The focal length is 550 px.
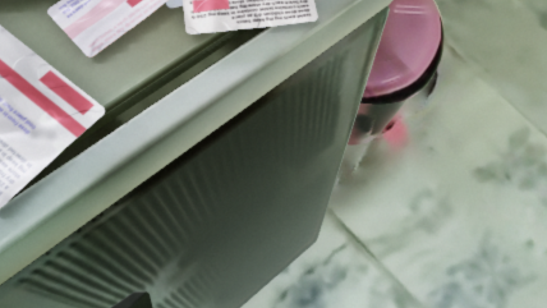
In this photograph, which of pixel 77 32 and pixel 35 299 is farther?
pixel 35 299

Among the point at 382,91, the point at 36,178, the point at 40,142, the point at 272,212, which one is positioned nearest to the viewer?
the point at 40,142

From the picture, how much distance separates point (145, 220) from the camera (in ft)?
1.168

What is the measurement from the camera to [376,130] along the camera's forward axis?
107.8cm

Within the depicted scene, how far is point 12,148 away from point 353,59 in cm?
21.9

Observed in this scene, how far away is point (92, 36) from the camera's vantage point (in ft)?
0.990

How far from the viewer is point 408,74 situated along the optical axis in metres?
0.854

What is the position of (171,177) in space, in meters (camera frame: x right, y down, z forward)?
(-0.058, 0.013, 0.330)

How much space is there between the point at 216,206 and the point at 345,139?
0.606ft

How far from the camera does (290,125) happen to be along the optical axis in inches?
16.00

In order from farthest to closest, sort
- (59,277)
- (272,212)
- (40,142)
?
(272,212) → (59,277) → (40,142)

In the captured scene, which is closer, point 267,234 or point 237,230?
point 237,230

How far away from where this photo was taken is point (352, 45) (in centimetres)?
36.1

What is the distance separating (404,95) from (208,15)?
0.604 m

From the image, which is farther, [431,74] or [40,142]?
[431,74]

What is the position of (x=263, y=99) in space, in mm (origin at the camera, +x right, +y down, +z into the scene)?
(-5, -34, 339)

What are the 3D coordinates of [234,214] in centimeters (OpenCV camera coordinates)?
(-3.3, 5.2, 49.1)

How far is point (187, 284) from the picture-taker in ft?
1.894

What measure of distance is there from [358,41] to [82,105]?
178mm

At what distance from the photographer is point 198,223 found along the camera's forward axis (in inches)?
17.26

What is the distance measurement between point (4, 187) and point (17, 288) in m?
0.070

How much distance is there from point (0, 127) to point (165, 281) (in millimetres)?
266

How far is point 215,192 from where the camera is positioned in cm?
40.7
